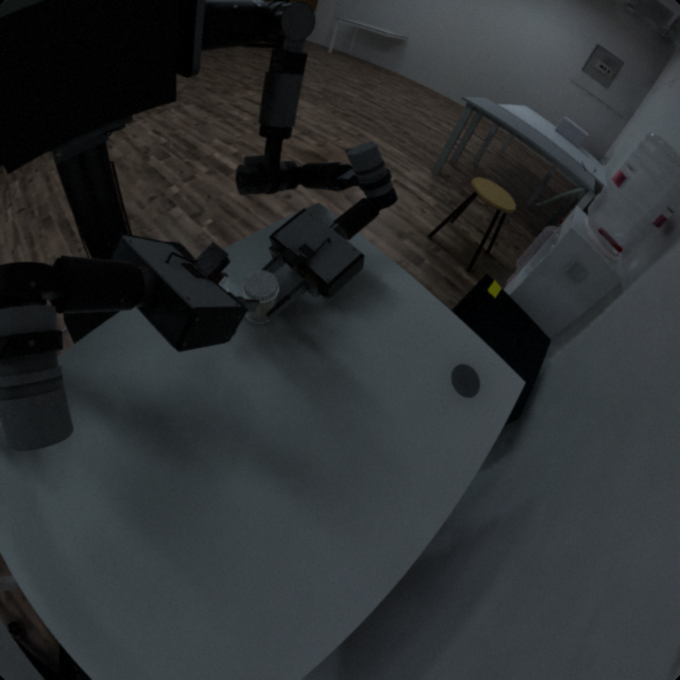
d(the stool located at (483,190), the water jug located at (626,197)) - 96.2 cm
Euclidean the point at (144,39)–the point at (47,517) - 73.3 cm
depth reading for the water jug located at (626,197) - 73.3 cm
the stool located at (483,190) range from camera - 161.0 cm
